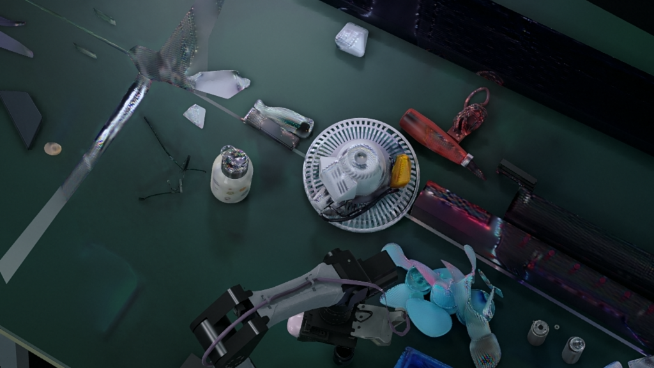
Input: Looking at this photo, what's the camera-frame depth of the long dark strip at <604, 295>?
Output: 15.2 feet.
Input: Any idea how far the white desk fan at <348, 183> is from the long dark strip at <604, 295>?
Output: 1.7 feet.
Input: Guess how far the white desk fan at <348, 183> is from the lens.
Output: 15.0 feet.
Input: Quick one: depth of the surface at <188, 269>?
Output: 15.2 feet.
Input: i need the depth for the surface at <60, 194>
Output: 15.3 feet.
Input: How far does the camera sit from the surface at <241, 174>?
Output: 15.0 feet.
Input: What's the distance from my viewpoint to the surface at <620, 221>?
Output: 15.6 feet.
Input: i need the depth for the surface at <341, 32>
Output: 15.8 feet.
